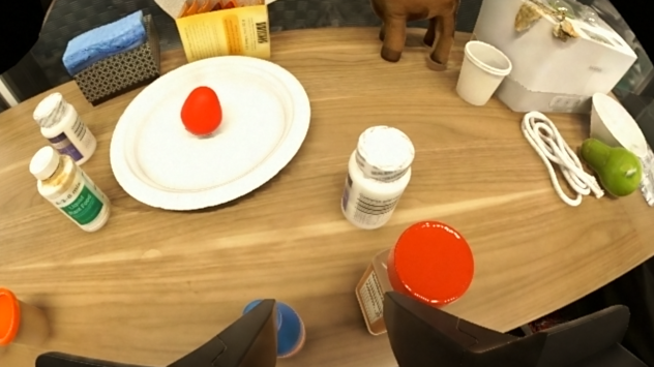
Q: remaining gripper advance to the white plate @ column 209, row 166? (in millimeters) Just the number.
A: 203
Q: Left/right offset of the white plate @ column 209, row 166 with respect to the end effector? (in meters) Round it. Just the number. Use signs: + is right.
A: -0.10
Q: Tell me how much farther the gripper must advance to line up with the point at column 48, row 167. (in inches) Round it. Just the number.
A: 4
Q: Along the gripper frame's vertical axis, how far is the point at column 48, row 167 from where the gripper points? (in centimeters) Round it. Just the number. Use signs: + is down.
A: -5
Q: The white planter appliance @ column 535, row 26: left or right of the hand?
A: right
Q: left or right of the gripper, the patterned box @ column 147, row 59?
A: left
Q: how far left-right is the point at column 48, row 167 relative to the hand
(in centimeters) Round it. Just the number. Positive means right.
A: -21
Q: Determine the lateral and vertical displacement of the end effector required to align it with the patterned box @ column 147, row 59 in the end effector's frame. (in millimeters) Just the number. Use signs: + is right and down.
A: (-200, -176)
